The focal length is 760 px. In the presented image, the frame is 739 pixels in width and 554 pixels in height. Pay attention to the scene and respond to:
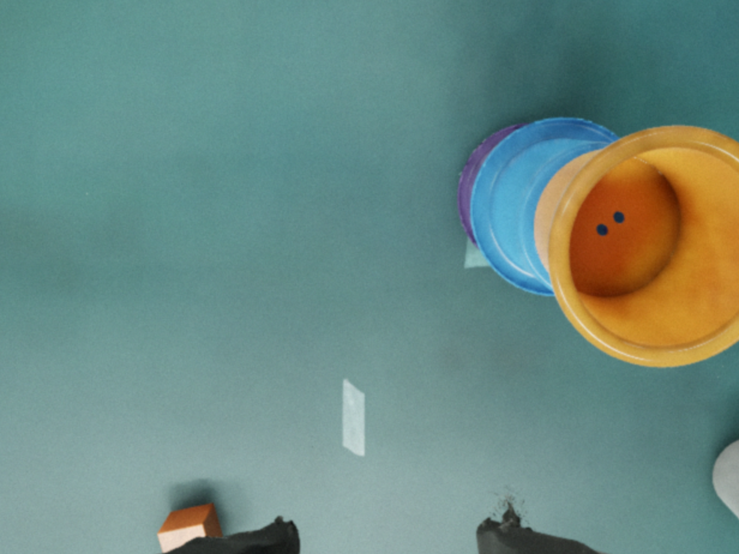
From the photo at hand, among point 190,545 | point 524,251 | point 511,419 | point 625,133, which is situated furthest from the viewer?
point 511,419

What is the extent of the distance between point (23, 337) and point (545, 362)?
0.914 feet

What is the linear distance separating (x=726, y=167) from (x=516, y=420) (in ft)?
0.807

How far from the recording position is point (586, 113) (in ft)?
1.245

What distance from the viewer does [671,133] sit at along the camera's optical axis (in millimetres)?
179

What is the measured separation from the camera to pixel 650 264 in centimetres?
24.0

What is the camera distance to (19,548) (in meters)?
0.430

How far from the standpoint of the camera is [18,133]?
1.285 ft

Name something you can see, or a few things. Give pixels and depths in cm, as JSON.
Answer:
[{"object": "orange cup", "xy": [676, 296], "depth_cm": 22.0}]

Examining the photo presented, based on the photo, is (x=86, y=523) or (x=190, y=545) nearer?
(x=190, y=545)

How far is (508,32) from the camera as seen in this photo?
14.74 inches

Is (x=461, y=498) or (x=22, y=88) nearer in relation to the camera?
(x=22, y=88)

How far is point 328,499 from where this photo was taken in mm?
419

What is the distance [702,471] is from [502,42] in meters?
0.255

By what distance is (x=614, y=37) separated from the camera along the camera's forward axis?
1.223ft

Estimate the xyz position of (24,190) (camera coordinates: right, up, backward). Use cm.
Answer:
(-17.7, 4.5, -39.6)

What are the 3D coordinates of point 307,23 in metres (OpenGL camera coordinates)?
(-0.031, 0.126, -0.377)

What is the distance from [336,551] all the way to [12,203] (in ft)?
0.836
